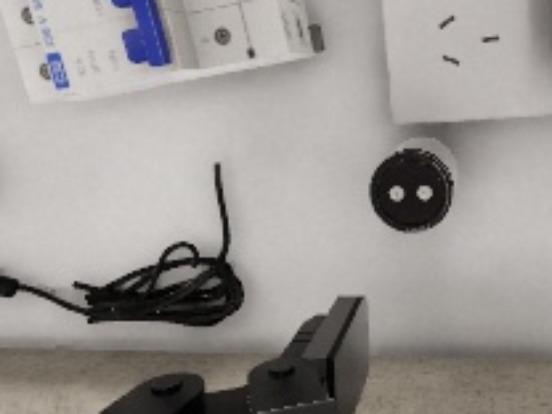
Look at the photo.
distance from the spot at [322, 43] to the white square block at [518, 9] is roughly 8cm
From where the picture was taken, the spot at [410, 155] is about 21cm away.
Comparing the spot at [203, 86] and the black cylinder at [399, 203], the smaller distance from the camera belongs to the black cylinder at [399, 203].
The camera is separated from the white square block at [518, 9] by 20cm.
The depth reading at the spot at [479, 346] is 26cm.
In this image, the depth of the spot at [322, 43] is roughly 25cm.
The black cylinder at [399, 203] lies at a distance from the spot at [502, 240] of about 7cm.
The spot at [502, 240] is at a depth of 25cm.
